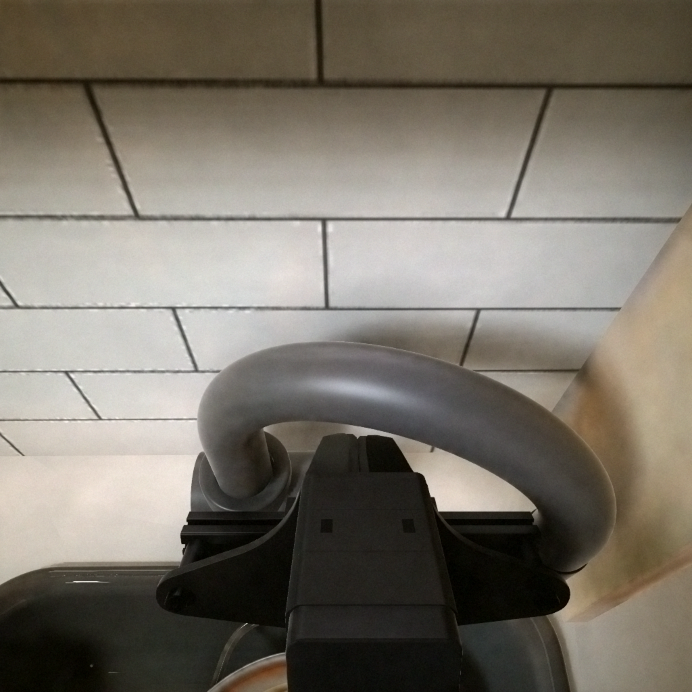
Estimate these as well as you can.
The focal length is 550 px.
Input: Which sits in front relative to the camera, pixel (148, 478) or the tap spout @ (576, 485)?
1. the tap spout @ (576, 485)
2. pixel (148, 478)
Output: 1
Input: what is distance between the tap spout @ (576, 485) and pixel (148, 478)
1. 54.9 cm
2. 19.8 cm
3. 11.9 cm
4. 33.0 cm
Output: 2
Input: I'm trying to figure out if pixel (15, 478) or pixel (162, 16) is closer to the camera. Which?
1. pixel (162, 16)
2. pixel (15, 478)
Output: 1
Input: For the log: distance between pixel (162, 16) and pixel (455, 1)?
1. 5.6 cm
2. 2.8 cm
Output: 1
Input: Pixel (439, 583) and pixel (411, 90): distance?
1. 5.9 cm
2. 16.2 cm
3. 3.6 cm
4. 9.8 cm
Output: 4
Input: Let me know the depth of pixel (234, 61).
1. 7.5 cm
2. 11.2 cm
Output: 2
